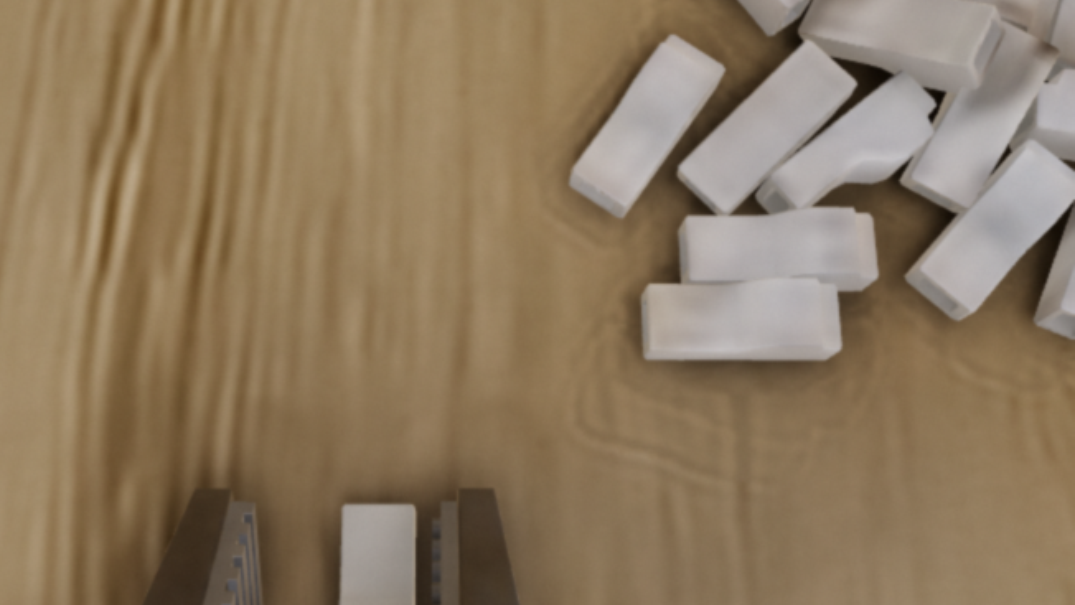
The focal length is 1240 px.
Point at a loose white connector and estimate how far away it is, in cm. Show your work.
Position in the image: (718, 167)
Endpoints: (697, 196), (834, 62)
Apparent span = √((834 − 697)² + (196 − 62)²) = 192 px
Actual span ≈ 2.7 cm
Depth = focal length × actual span / apparent span = 1240 × 2.7 / 192 = 17.4 cm
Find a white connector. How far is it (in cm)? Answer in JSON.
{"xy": [376, 544], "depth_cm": 16.7}
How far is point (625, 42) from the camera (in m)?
0.194
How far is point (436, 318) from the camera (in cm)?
18.2
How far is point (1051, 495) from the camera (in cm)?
17.5
